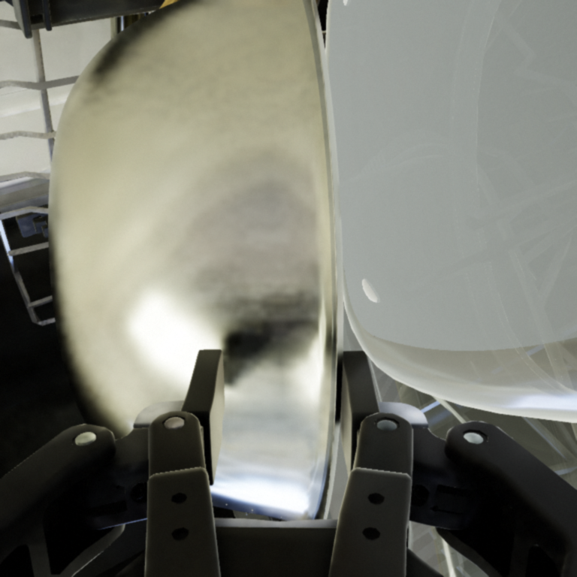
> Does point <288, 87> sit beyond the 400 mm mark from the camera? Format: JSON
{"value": false}
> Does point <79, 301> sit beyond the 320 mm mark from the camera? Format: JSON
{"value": false}
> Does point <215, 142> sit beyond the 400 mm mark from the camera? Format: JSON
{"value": false}
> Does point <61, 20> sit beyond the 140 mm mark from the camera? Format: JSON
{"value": true}
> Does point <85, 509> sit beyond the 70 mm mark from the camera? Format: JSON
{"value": true}
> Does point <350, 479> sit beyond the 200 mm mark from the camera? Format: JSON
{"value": false}
